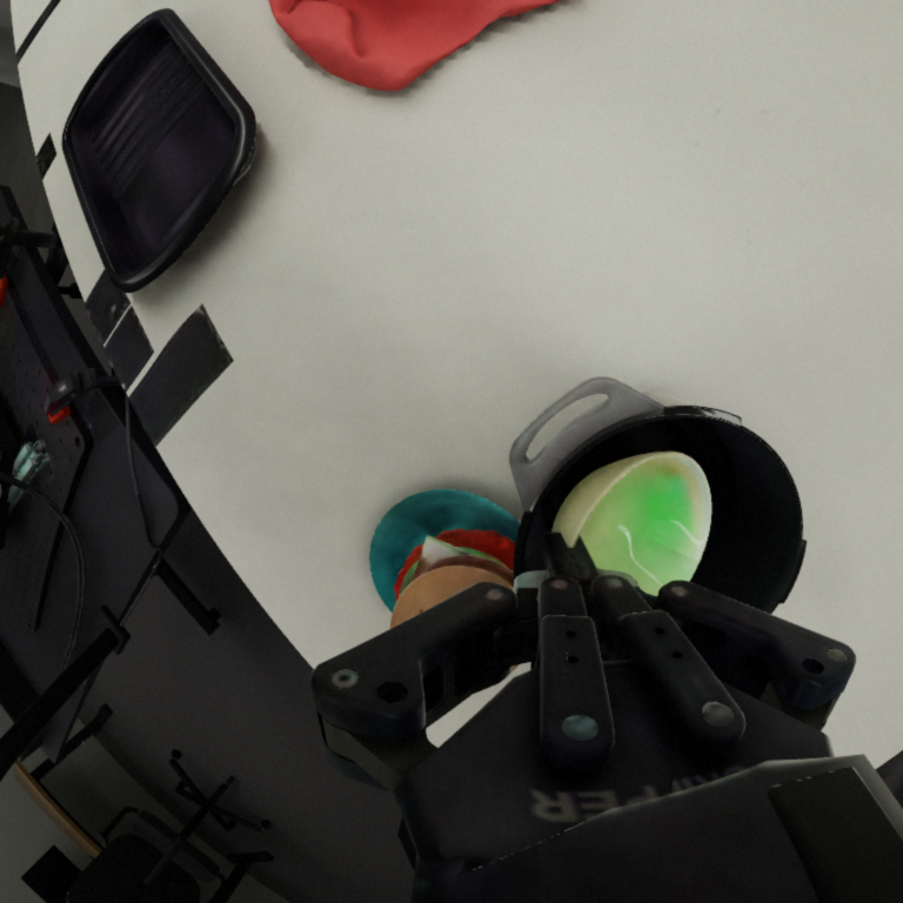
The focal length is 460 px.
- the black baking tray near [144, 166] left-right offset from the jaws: left 28.4 centimetres
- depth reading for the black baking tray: 25.1 centimetres
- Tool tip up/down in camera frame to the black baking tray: up
